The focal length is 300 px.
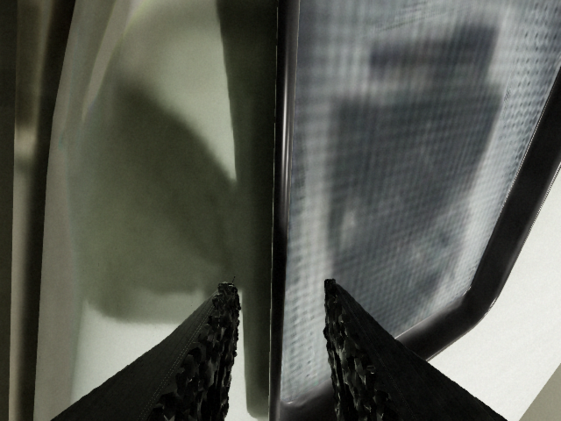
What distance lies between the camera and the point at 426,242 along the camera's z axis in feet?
0.57

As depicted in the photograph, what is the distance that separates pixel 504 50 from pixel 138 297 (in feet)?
0.61

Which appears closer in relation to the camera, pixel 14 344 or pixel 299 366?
pixel 299 366

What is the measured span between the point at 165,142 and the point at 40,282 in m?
0.29

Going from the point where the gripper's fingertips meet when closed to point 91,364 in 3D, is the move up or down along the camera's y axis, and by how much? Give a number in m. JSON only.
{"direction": "down", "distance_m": 0.033}

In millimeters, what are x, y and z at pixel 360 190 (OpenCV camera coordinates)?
(33, -8, 123)

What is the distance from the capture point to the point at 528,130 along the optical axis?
18.3cm

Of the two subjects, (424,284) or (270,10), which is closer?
(270,10)

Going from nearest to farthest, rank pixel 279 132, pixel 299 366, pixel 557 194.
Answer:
pixel 279 132, pixel 299 366, pixel 557 194

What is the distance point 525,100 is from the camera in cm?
16.6

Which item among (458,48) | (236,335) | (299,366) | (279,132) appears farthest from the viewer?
(299,366)

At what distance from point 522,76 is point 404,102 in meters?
0.09

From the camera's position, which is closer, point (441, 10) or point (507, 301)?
point (441, 10)

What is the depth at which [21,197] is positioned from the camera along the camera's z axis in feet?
0.84

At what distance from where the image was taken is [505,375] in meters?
0.59

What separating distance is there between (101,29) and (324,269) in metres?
0.14

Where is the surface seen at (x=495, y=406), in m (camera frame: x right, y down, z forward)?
(0.513, 0.467, 0.712)

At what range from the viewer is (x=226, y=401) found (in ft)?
0.27

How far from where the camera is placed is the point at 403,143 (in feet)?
0.41

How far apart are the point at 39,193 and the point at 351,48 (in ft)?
0.94

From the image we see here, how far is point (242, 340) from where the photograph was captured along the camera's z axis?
0.424 ft

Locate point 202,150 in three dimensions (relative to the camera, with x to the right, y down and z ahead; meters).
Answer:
(-0.024, -0.018, 0.091)

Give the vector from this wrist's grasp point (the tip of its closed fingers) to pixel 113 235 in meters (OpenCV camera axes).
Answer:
(-0.058, -0.020, 0.004)

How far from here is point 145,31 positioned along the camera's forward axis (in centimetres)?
8.6

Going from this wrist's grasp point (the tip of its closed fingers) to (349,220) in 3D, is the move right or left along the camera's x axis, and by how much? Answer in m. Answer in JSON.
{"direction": "right", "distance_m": 0.029}

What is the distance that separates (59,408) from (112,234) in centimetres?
13.6

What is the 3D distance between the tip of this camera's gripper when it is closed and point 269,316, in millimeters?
37
